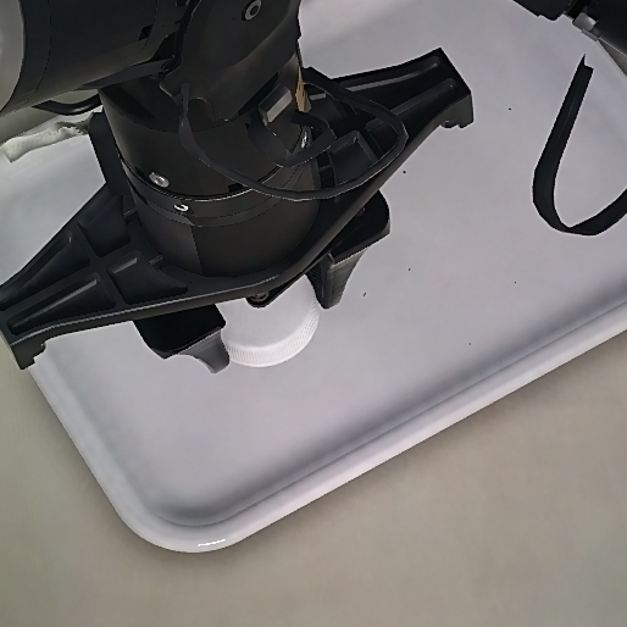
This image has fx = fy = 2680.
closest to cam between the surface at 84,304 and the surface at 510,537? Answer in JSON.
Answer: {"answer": "surface at 84,304"}
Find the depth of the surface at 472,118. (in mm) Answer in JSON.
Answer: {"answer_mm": 856}
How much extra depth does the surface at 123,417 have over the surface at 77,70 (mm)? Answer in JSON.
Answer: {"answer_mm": 349}
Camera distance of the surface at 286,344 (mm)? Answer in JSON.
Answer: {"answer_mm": 905}
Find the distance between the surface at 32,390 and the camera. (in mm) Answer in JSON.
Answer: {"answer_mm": 1012}
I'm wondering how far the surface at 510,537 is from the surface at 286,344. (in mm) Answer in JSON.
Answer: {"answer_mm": 129}
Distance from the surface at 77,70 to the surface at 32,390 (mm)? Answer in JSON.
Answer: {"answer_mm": 374}
